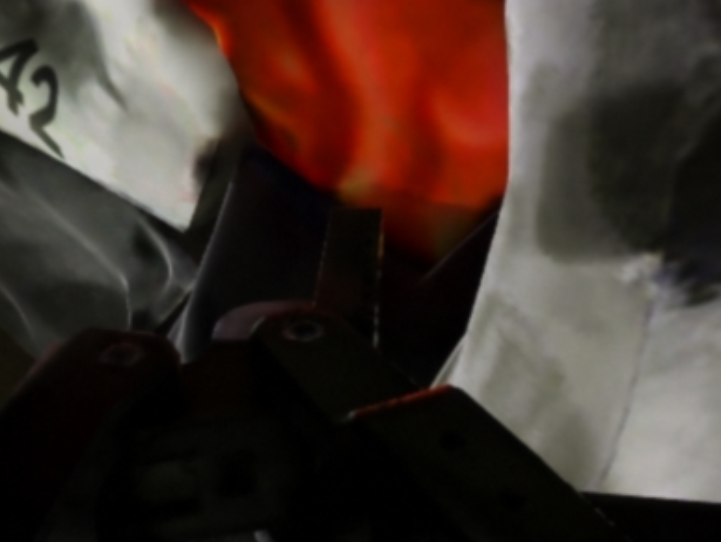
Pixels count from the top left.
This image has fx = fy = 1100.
<question>So how far away from us is the surface at column 53, row 95 in this picture?
Options: 11.1 inches | 22.2 inches</question>
<answer>11.1 inches</answer>
<question>From this vantage point, how far off is the surface at column 464, row 88?
Options: 9.3 inches | 1.9 inches | 4.2 inches | 0.9 inches</question>
<answer>9.3 inches</answer>
<question>From where the camera sits, does the surface at column 703, row 123 lie nearer than the surface at column 300, row 481?
Options: No | Yes</question>
<answer>No</answer>
<question>Which has the larger distance to the camera, the surface at column 237, row 196 or the surface at column 356, row 425?
Options: the surface at column 237, row 196 | the surface at column 356, row 425</question>
<answer>the surface at column 237, row 196</answer>
